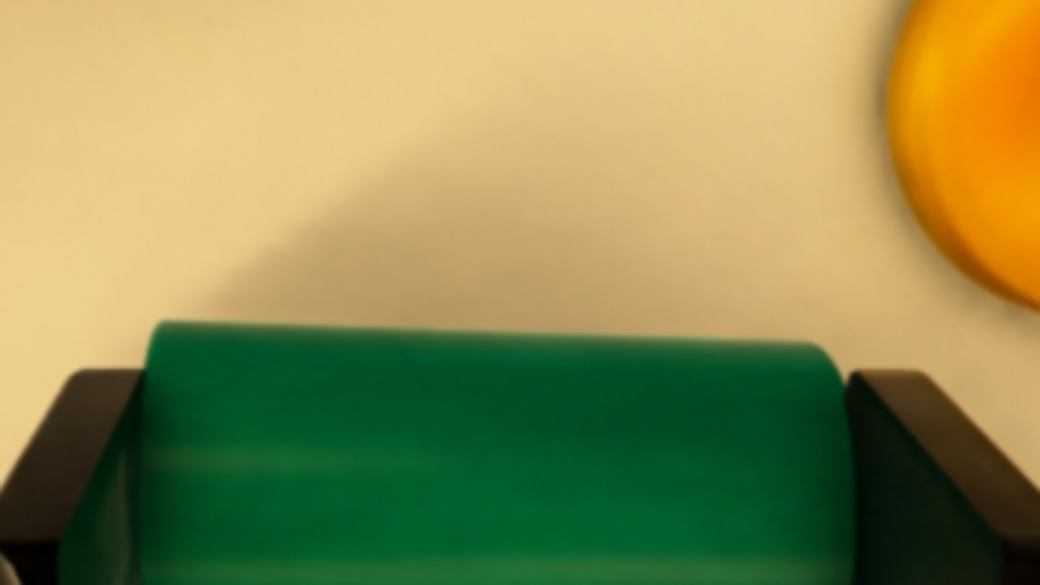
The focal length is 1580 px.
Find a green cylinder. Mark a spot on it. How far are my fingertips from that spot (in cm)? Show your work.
Where the fingertips would meet: pixel (492, 455), depth ≈ 13.9 cm
Green cylinder: pixel (241, 517), depth ≈ 12.6 cm
Ahead = object depth − fingertip depth = 12.6 − 13.9 = -1.3 cm
Right of the fingertips ≈ -2.1 cm
Down from the fingertips ≈ 0.3 cm
Straight-line distance = √(ahead² + right² + down²) = √((-1.3)² + (-2.1)² + 0.3²) = 2.5 cm
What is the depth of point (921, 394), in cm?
12.3
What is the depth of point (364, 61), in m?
0.254
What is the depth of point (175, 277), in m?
0.263
